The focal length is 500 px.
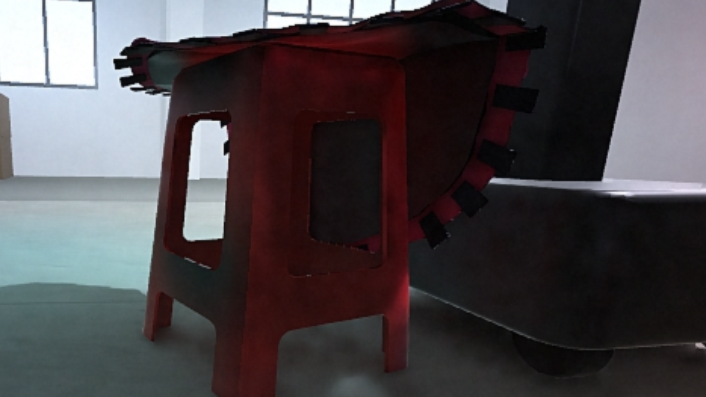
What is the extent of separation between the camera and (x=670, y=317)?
0.901 m

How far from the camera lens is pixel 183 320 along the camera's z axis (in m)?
0.999

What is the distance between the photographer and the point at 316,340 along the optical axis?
3.235 ft

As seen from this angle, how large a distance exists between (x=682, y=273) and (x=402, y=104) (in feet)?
1.536

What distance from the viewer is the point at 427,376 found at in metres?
0.882

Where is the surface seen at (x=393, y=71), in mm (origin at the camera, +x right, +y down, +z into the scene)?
(38, -185, 858)

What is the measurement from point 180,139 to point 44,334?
46.7 cm

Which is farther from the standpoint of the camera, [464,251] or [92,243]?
[92,243]

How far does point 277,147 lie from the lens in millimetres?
695

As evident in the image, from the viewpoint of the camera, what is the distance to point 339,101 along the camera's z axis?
0.777m

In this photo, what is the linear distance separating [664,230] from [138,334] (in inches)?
33.49

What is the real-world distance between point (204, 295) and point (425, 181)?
41.4 centimetres

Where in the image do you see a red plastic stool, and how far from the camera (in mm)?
[247,266], 671 mm

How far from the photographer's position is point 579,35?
1160 millimetres

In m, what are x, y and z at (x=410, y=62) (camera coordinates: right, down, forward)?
(0.063, -0.204, 0.891)

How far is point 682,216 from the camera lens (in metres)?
0.878
